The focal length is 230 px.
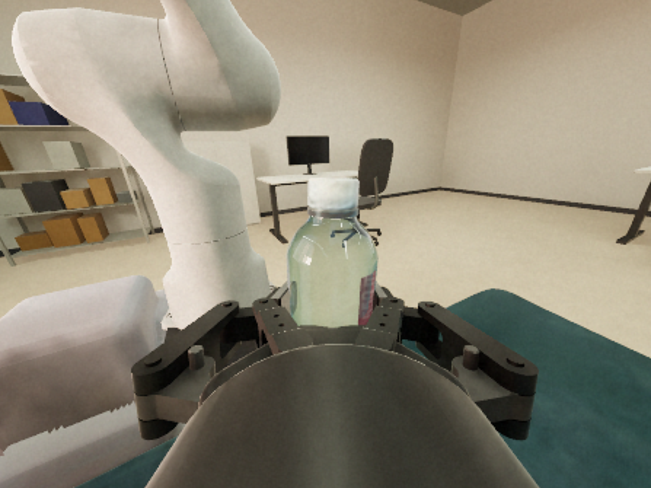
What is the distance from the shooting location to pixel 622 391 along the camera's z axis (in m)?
0.256

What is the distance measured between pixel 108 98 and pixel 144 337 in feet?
1.217

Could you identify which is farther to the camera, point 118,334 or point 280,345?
point 118,334

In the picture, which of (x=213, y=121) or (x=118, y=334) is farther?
(x=118, y=334)

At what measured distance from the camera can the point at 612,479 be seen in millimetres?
189

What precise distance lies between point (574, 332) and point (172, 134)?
1.993 feet

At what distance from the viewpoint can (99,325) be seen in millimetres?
362

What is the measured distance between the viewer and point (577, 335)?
332 mm

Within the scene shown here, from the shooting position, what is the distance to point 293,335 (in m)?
0.083

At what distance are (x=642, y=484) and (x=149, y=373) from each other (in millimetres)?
366

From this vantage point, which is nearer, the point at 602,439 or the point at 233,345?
the point at 233,345

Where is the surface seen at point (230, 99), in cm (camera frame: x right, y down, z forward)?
(-11.0, -16.8, 27.4)

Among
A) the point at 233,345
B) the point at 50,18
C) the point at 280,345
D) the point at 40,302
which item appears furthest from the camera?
the point at 40,302

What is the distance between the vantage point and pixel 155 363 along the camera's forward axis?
0.078 metres

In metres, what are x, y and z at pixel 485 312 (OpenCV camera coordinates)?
(0.270, 0.117, 0.388)

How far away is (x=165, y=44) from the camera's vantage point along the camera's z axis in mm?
236

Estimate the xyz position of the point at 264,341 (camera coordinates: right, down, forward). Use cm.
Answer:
(-2.8, 4.5, 10.8)

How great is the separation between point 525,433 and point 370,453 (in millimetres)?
88

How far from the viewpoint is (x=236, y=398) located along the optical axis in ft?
0.128

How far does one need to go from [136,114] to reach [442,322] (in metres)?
0.332

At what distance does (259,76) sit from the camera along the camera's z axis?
10.88 inches

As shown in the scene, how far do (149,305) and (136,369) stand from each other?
498mm

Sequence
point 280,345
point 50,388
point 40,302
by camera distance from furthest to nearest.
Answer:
1. point 40,302
2. point 50,388
3. point 280,345
